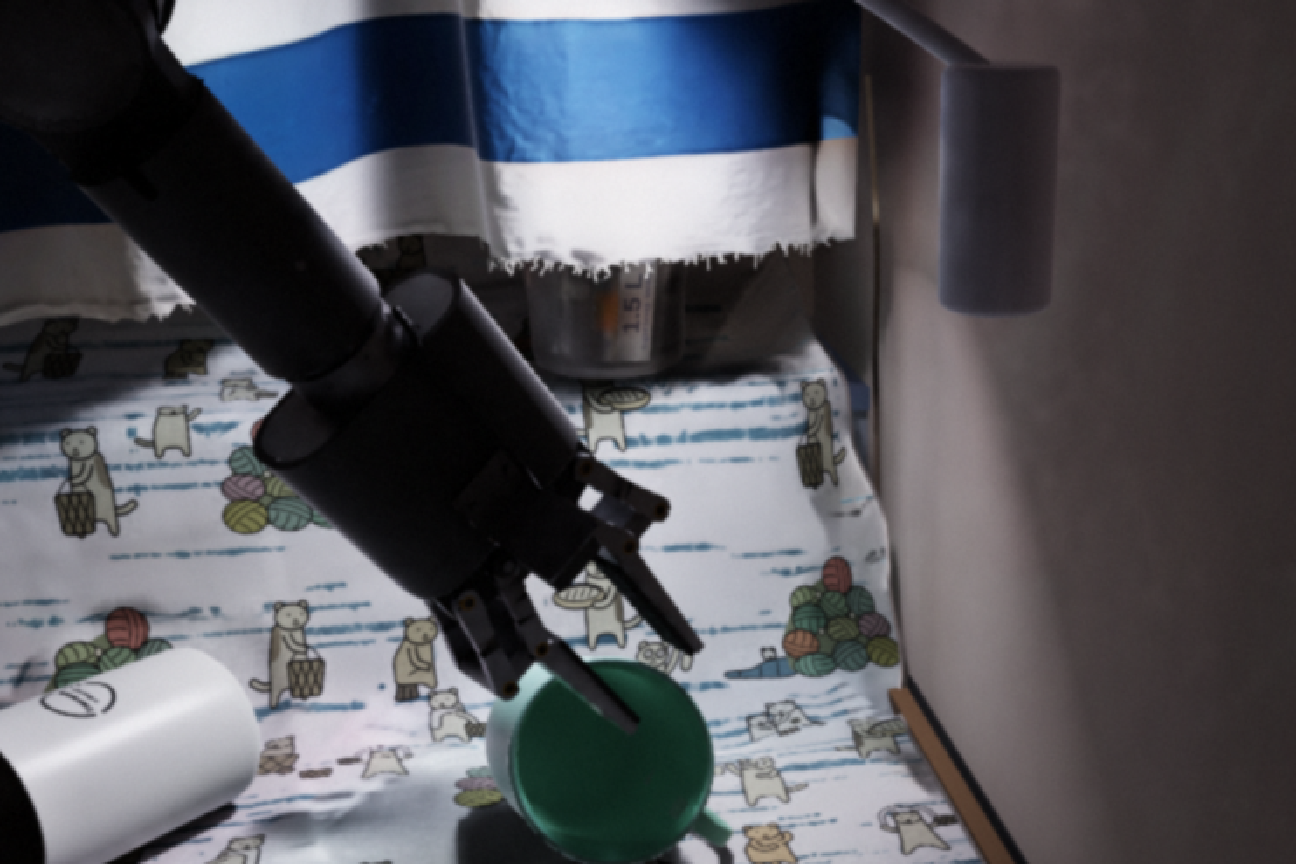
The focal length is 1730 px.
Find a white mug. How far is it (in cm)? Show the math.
Pixel: (151, 721)
Edge pixels: (59, 687), (137, 848)
Size in the image = √((137 − 59)² + (848 − 687)²) = 179 px
Physical size ≈ 7.8 cm
Depth = focal length × physical size ÷ size in the image = 1730 × 7.8 ÷ 179 = 75.4 cm
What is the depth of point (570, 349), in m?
0.938
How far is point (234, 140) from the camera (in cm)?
51.8
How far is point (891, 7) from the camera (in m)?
0.642
